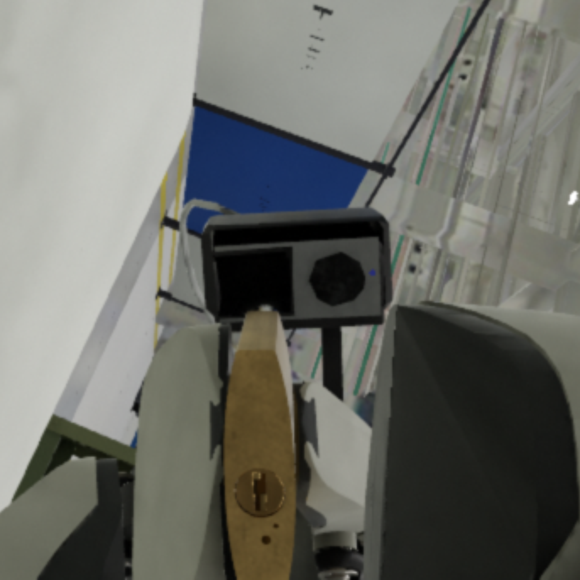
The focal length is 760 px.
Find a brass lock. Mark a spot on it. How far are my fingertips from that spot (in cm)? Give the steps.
Where the fingertips would meet: pixel (239, 517), depth ≈ 8.7 cm
Brass lock: pixel (251, 391), depth ≈ 12.6 cm
Forward = object depth - fingertip depth = 12.6 - 8.7 = 3.9 cm
Right of the fingertips ≈ 0.4 cm
Down from the fingertips ≈ -0.5 cm
Total distance = √(forward² + right² + down²) = √(3.9² + 0.4² + (-0.5)²) = 4.0 cm
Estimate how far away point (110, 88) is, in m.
0.495
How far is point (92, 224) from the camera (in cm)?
58.3
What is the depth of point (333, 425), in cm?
15.5
